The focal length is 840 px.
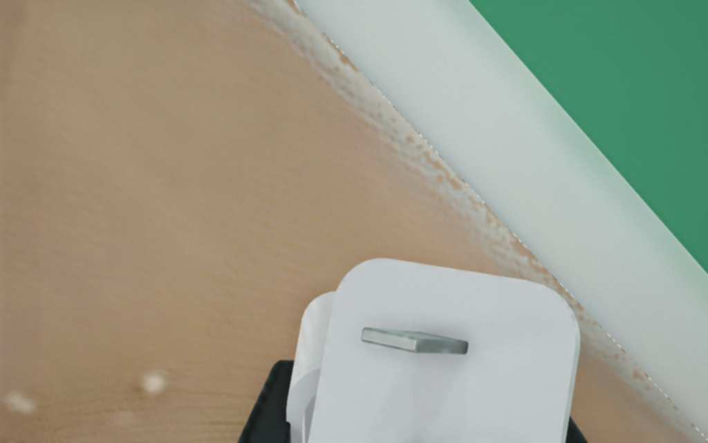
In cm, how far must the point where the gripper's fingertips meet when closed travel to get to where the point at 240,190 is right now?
5.4

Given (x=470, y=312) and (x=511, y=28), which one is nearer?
(x=470, y=312)

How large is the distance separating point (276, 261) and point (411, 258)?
26 millimetres

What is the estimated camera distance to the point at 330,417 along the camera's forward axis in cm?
9.5

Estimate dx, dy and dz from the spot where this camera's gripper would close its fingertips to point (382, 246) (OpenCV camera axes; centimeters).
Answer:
(-0.2, -1.9, 3.7)

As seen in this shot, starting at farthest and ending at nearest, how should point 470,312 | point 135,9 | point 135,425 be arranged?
point 135,425 > point 135,9 > point 470,312

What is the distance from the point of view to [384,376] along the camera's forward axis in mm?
92

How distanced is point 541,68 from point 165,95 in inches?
2.89

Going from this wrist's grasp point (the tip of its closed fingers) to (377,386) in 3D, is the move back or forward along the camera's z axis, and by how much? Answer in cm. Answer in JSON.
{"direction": "back", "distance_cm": 3.4}

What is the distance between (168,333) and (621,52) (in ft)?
0.348

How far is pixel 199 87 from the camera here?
156 mm

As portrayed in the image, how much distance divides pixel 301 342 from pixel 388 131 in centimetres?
5.3

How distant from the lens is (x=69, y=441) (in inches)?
6.88

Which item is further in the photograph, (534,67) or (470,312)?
(534,67)

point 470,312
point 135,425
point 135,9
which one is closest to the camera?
point 470,312

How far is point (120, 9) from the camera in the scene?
0.153 meters

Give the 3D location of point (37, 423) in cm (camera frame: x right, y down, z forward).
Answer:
(-6.5, 4.2, 17.4)

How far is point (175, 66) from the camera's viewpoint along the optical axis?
0.155 meters

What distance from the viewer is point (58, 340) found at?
169mm

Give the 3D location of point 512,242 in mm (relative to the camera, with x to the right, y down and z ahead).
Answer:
(31, 4, 163)

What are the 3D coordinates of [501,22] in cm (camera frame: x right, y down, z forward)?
(2.9, -3.9, 16.5)

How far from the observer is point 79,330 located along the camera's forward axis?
0.553 ft

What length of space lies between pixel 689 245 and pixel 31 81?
0.135 meters

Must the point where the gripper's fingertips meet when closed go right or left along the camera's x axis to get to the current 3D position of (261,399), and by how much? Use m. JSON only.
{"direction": "left", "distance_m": 0.020}

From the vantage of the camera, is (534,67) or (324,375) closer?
(324,375)

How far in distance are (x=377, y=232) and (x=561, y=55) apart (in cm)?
5.1

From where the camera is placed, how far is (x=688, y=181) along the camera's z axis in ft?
0.566
